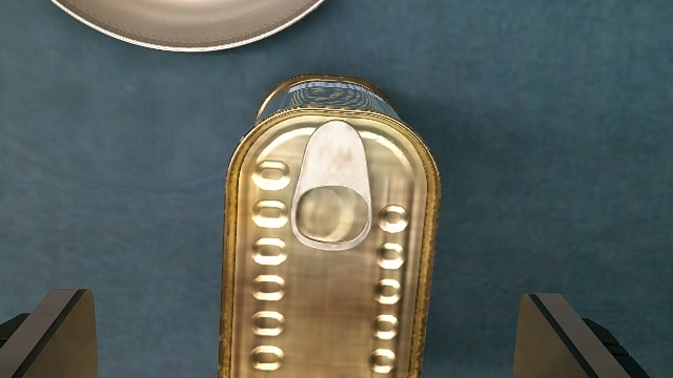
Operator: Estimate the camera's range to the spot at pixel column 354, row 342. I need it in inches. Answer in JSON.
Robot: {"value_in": 7.7}
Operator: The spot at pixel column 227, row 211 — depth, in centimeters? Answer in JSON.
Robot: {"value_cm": 18.1}
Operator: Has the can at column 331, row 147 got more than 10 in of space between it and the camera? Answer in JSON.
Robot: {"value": false}
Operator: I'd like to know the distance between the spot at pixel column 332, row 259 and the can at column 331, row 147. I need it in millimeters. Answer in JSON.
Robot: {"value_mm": 30}
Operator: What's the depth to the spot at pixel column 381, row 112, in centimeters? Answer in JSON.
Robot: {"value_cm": 17.6}
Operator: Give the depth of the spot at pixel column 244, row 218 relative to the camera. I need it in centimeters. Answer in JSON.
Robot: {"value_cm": 18.5}
